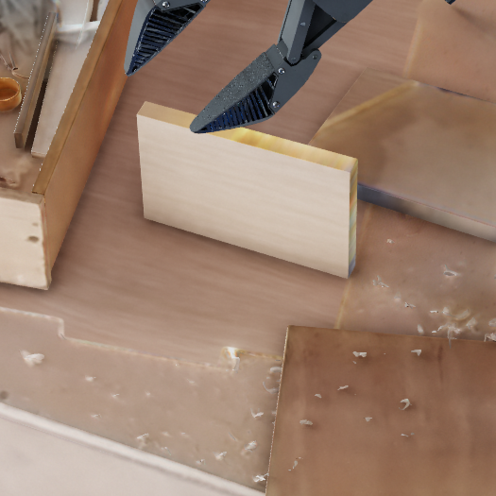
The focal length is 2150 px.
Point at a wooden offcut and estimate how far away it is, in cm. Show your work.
Pixel: (250, 206)
Endpoints: (139, 160), (356, 219)
Size in the image = √((356 - 139)² + (219 - 160)²) = 225 px
Real size ≈ 16.9 cm
Depth = focal length × real size / size in the image = 2150 × 16.9 / 225 = 161.5 cm
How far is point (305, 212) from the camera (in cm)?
154.6
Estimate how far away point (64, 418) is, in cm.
150.0
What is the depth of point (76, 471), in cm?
153.3
